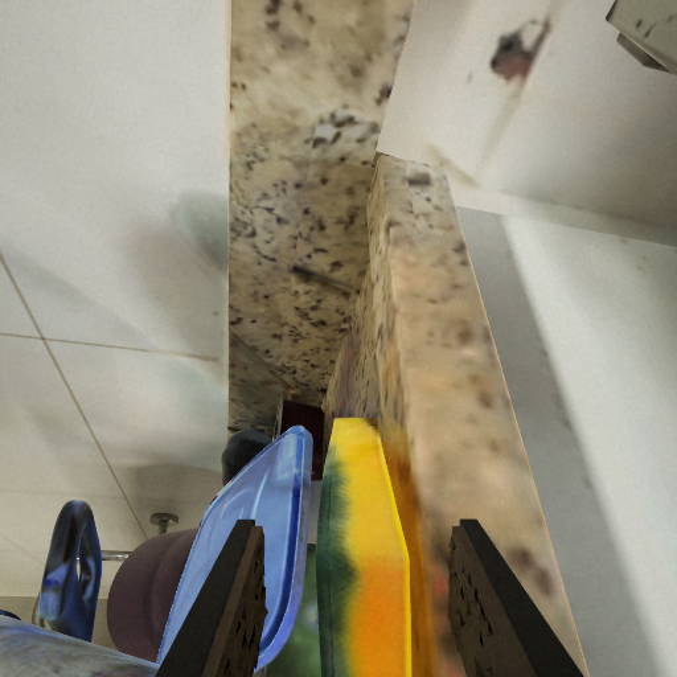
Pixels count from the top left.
How far is the spot at (310, 648) laterally from where the fingertips are, in cm? -> left: 2.2
How far is the spot at (197, 575) laterally from where the fingertips are, in cm? -> left: 10.3
How far is the spot at (340, 489) laterally from where the fingertips are, in cm? -> left: 0.4
From the camera's perspective on the wrist, up or down to point at the spot at (310, 648)? -> down
